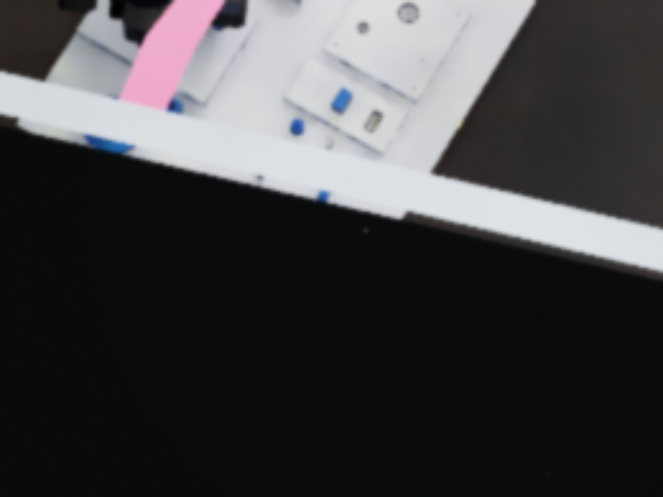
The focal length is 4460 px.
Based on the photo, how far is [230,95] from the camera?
451.3 cm

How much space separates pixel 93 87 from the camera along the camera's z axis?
4.513 m

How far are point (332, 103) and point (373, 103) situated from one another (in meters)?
0.045

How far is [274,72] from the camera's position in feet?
14.829

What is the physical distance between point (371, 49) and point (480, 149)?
150mm

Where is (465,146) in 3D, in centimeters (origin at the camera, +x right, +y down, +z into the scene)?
(13.5, -10.3, 450.8)

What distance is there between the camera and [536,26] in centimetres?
454.3

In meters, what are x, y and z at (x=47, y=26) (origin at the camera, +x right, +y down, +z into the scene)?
(-0.289, -0.225, 4.537)

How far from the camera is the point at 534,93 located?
4524 millimetres

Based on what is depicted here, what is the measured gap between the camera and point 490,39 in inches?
178.42

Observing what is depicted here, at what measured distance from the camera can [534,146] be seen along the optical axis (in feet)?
14.794

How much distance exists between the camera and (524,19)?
4538 millimetres

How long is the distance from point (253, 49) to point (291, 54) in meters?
0.039

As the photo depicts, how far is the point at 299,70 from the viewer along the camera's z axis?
4.521 metres

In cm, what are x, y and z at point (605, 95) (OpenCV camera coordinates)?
(27.8, -15.5, 452.4)
